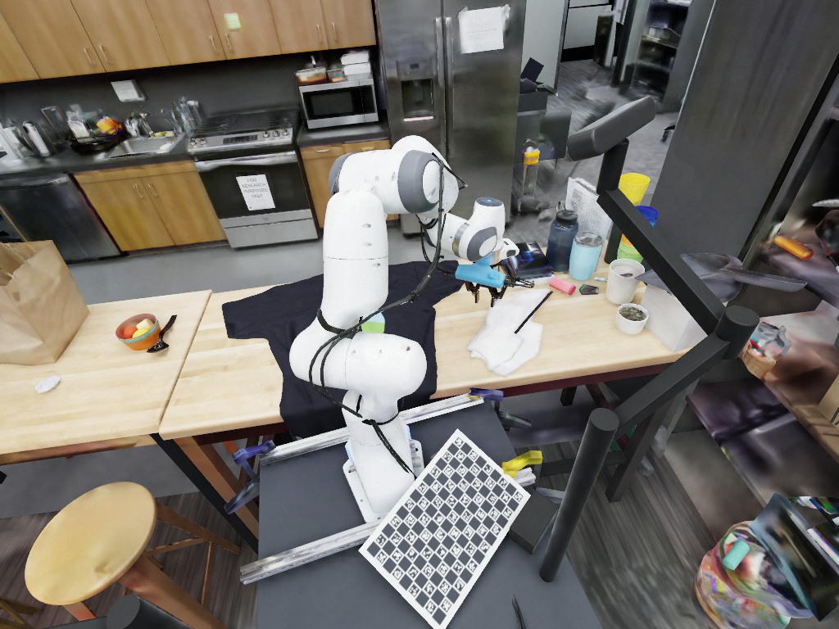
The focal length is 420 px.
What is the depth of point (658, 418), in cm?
144.8
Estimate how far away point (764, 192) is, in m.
1.269
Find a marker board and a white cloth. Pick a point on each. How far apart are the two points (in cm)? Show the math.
Marker board: pixel (462, 524), depth ≈ 82.1 cm
White cloth: pixel (505, 323), depth ≈ 131.5 cm
Offset in the image plane ≈ 42.3 cm
Depth offset = 131.5 - 82.1 = 49.4 cm
Straight-line distance = √(offset in the image plane² + depth offset²) = √(42.3² + 49.4²) = 65.0 cm
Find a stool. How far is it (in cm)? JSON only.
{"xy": [109, 522], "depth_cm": 126.4}
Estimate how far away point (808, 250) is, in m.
1.205
